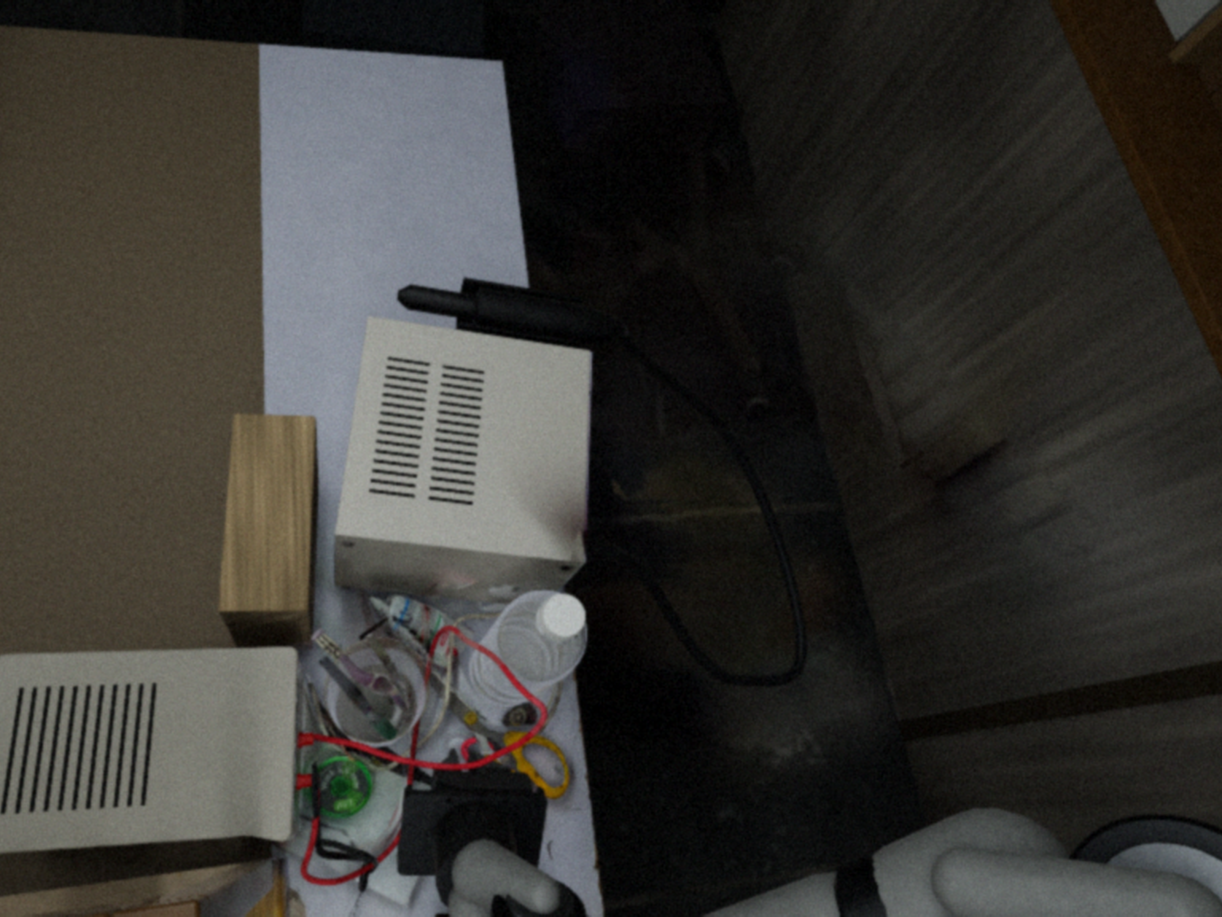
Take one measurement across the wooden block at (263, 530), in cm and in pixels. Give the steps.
Physical span ~ 6.9 cm
Opposite edges: (224, 529), (316, 533)
Span in the image = sqrt((316 - 224)**2 + (533 - 529)**2) = 92 px
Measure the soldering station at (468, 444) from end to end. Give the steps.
Physical span ~ 23.4 cm
Opposite edges: (455, 598), (479, 324)
Span in the image = sqrt((479 - 455)**2 + (598 - 324)**2) = 275 px
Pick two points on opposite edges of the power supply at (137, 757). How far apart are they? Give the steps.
Physical span ~ 12.0 cm
Opposite edges: (135, 651), (140, 843)
Span in the image = sqrt((140 - 135)**2 + (843 - 651)**2) = 192 px
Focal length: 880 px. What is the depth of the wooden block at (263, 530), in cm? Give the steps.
Depth = focal length * physical span / span in the image = 880 * 6.9 / 92 = 66.0 cm
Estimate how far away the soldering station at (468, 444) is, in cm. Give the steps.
Depth = focal length * physical span / span in the image = 880 * 23.4 / 275 = 74.9 cm
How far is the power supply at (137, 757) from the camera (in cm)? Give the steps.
Depth = focal length * physical span / span in the image = 880 * 12.0 / 192 = 55.0 cm
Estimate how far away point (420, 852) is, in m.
0.620
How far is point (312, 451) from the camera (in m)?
0.654
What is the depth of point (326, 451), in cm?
81.6
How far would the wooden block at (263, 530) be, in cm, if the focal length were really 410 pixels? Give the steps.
Depth = focal length * physical span / span in the image = 410 * 6.9 / 92 = 30.8 cm
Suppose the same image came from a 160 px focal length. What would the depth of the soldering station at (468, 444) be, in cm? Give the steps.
Depth = focal length * physical span / span in the image = 160 * 23.4 / 275 = 13.6 cm
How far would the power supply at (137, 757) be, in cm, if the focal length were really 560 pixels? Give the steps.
Depth = focal length * physical span / span in the image = 560 * 12.0 / 192 = 35.0 cm
